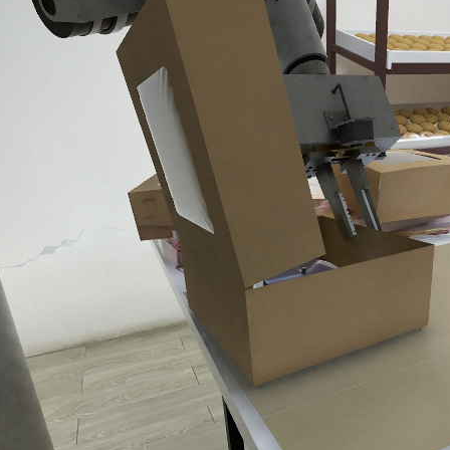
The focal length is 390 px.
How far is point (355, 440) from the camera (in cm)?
21.4
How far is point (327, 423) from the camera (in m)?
0.228
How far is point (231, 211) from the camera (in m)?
0.218
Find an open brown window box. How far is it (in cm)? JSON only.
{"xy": [185, 109], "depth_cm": 20.9}
